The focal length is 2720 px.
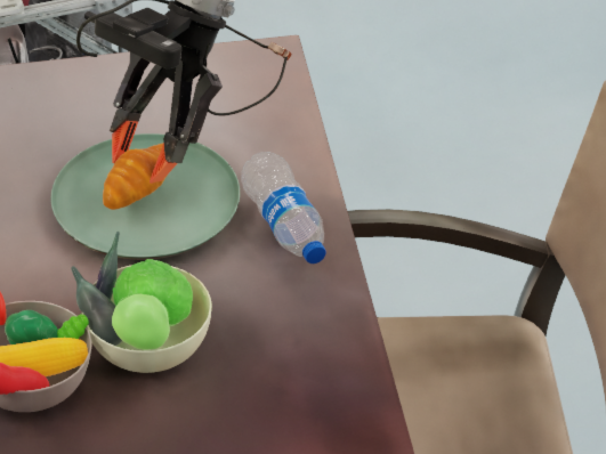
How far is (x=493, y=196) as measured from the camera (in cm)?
496.2

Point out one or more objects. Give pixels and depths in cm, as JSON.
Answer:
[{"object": "clear water bottle", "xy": [295, 220], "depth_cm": 365.8}, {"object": "beige chair", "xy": [477, 404], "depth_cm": 386.1}, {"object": "toy cabbage", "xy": [152, 284], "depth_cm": 350.1}, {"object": "croissant", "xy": [129, 188], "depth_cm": 371.3}]

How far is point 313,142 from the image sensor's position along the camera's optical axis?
12.739ft

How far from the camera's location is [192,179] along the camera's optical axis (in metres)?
3.808

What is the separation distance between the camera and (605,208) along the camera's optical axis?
381.0cm

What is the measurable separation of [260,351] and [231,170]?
13.61 inches

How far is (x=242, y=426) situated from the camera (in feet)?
11.336

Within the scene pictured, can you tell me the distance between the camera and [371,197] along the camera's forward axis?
4.957 m

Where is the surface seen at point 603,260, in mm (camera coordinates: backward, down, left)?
(-3813, 47, -419)

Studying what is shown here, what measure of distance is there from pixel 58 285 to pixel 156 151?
25.1 centimetres

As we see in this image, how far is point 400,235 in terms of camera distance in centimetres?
394.9

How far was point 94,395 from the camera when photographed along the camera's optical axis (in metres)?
3.495

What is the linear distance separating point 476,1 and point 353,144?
20.21 inches

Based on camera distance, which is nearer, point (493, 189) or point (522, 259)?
point (522, 259)

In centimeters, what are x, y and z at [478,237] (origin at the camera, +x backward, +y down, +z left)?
(-395.1, 1.6, -25.5)

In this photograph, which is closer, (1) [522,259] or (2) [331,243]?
(2) [331,243]

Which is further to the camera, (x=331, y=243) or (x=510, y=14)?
(x=510, y=14)

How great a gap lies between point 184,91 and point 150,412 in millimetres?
487
